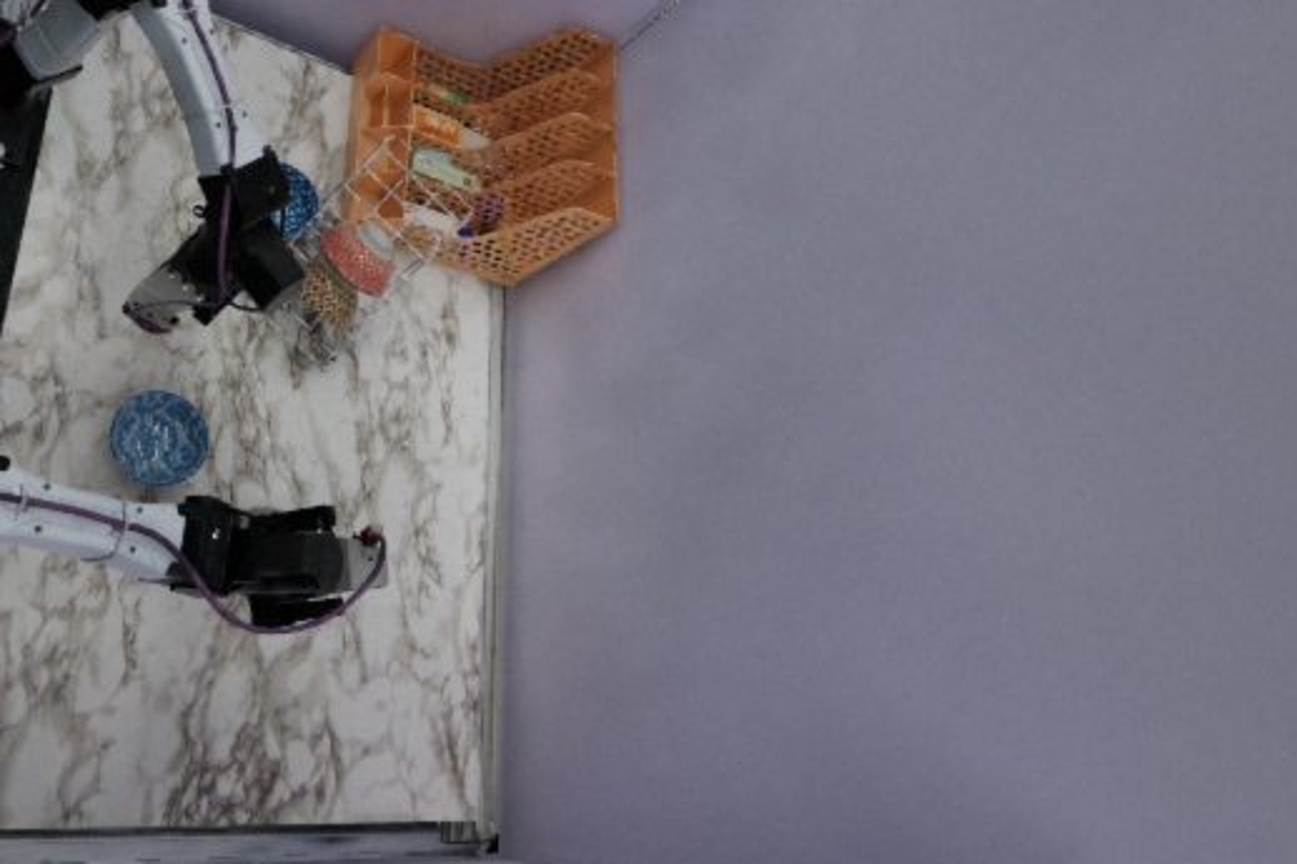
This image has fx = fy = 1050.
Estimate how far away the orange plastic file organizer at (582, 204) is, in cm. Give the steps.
Actual size ≈ 41.4 cm
Edges: (346, 154), (615, 157)
Size in pixels = √((615 - 346)² + (157 - 154)²) = 269 px
Depth = focal length × actual size / size in pixels = 1050 × 41.4 / 269 = 161.6 cm
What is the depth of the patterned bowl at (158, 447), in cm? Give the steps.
Actual size ≈ 11.5 cm
Edges: (110, 438), (207, 438)
Size in pixels = 207 - 110 = 97 px
Depth = focal length × actual size / size in pixels = 1050 × 11.5 / 97 = 124.5 cm
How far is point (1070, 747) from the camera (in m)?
0.871
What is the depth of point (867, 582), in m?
1.067
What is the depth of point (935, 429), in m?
1.040
